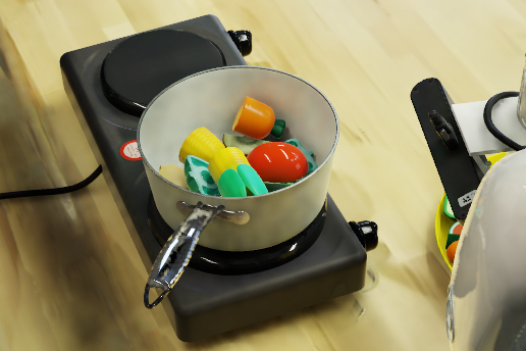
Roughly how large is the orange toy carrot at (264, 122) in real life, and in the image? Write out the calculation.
True span ≈ 4.9 cm
Endpoints: (237, 112), (284, 131)
Span in pixels = √((284 − 237)² + (131 − 112)²) = 51 px
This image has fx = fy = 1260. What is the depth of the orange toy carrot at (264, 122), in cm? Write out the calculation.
Distance from the camera = focal length × true span ÷ span in pixels = 1260 × 4.9 ÷ 51 = 121.1 cm
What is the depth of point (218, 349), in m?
1.182
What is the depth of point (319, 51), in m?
1.471
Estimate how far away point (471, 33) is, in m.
1.471
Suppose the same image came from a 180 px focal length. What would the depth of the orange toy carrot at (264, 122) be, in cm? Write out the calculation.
Distance from the camera = focal length × true span ÷ span in pixels = 180 × 4.9 ÷ 51 = 17.3 cm
